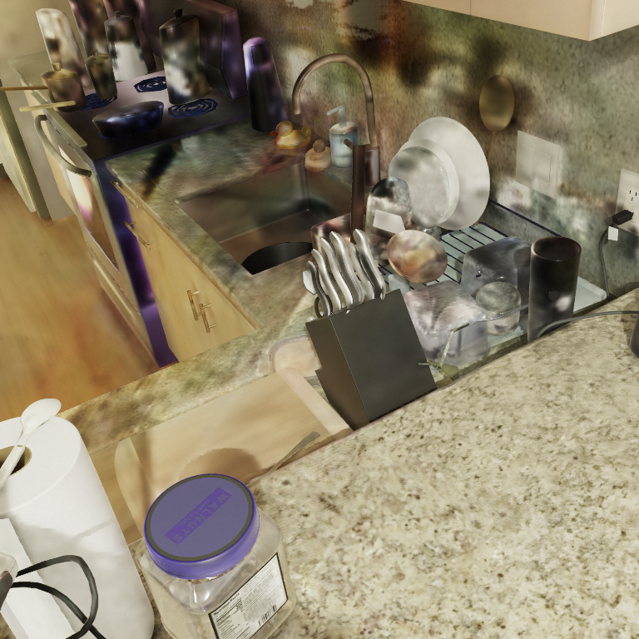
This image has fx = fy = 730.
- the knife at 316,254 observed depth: 1.15 metres
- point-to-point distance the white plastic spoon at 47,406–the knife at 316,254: 0.53 metres
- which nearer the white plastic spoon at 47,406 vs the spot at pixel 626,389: The white plastic spoon at 47,406
